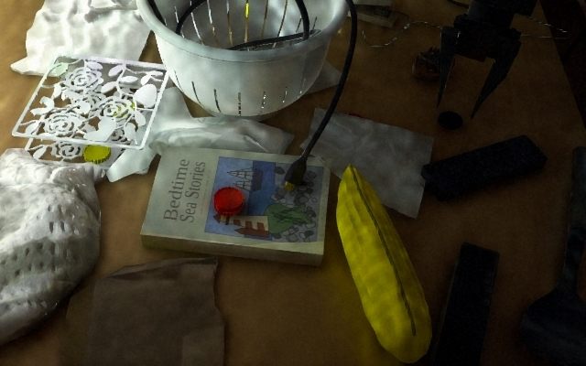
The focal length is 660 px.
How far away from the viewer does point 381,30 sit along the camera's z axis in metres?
1.037

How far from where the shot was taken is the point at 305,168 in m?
0.759

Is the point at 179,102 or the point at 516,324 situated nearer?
the point at 516,324

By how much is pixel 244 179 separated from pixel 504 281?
0.312m

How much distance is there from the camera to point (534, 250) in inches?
30.12

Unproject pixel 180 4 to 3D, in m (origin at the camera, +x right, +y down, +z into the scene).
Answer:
(-0.150, -0.239, 0.887)

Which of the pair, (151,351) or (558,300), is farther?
(558,300)

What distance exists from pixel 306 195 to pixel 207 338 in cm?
20.2

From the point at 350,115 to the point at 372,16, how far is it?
0.765 feet

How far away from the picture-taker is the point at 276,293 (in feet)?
2.306

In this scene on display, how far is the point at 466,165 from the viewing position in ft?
2.699

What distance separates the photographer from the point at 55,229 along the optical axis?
2.248 ft

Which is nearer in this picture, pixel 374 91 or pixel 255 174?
pixel 255 174

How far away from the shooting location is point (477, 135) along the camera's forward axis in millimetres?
889

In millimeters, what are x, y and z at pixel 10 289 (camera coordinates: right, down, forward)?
(-276, 104, 648)

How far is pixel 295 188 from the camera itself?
0.766m

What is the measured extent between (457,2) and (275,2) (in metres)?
0.346
